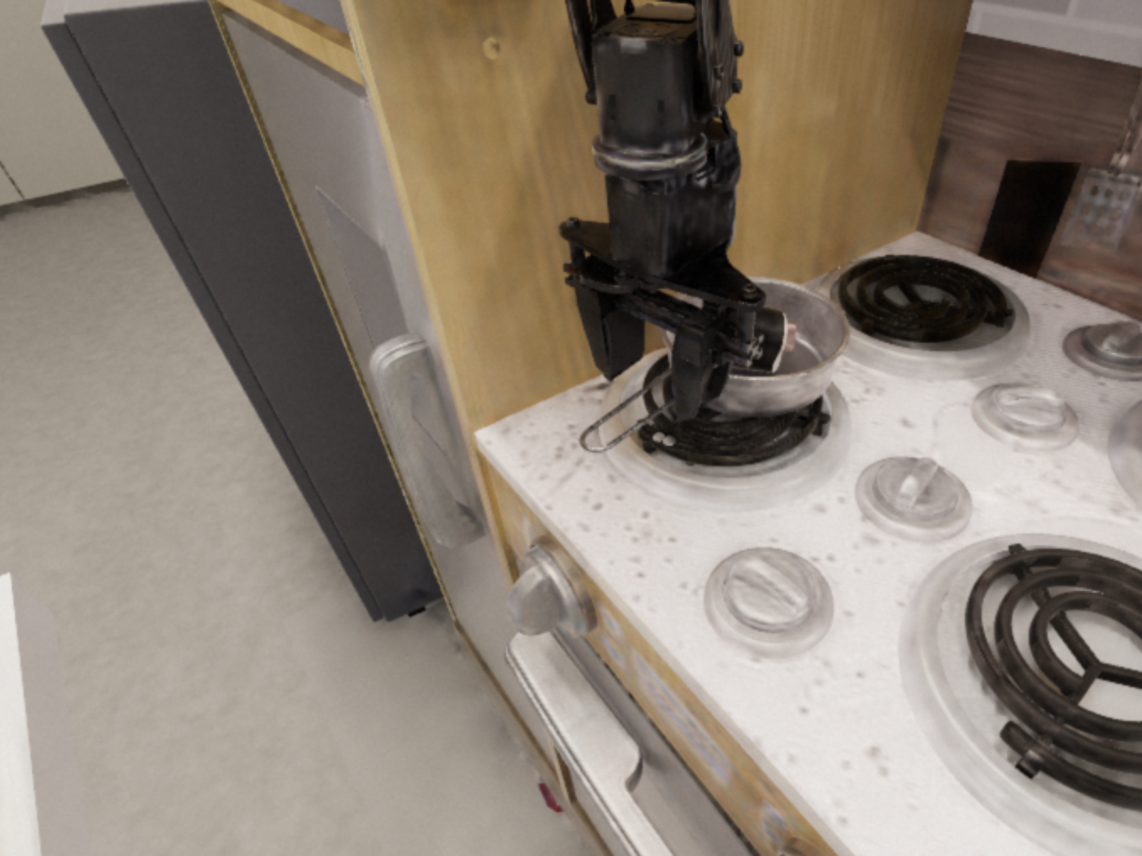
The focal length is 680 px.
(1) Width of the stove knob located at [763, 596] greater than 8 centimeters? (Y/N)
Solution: N
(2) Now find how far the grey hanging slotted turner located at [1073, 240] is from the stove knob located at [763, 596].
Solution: about 29 centimeters
